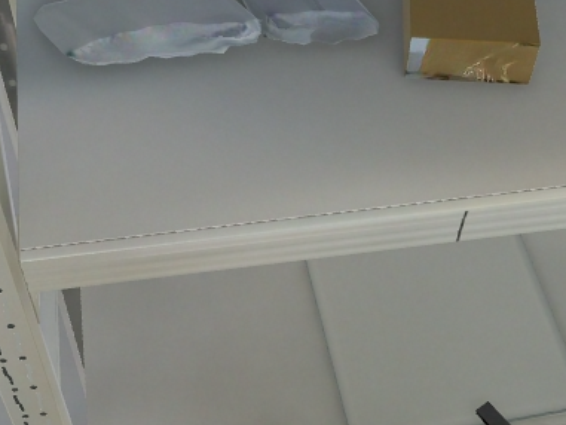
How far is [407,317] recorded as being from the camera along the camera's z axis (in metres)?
1.39

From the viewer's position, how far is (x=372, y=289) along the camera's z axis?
141.3cm

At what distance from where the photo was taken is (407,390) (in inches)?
52.39

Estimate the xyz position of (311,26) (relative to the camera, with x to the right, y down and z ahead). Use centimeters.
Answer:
(2.6, -17.1, 98.8)

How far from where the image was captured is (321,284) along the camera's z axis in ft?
4.64

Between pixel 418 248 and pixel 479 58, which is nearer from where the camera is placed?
pixel 479 58

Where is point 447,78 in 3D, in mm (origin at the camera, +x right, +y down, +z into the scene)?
(151, -123, 988)

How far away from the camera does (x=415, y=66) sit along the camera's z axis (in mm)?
978

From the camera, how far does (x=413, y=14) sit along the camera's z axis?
966 millimetres

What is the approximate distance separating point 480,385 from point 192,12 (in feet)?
2.03

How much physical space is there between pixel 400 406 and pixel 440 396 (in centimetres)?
5.2

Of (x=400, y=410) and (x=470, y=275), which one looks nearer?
(x=400, y=410)

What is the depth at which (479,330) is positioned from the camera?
1.38 metres

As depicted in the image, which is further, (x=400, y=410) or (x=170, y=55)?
(x=400, y=410)

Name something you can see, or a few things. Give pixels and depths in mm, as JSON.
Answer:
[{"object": "grey package", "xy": [70, 30], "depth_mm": 985}, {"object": "small carton", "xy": [467, 40], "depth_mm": 949}]

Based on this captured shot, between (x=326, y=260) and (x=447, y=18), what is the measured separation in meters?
0.54

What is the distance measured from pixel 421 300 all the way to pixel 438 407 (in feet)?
0.49

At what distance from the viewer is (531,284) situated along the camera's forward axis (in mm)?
1423
